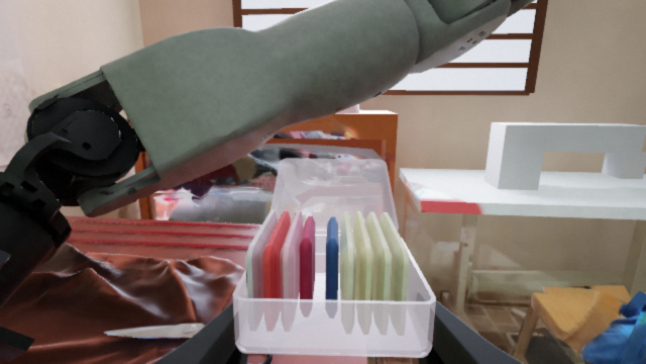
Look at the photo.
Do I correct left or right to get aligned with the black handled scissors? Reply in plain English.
The answer is left.
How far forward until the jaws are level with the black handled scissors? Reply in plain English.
About 191 mm along the axis.
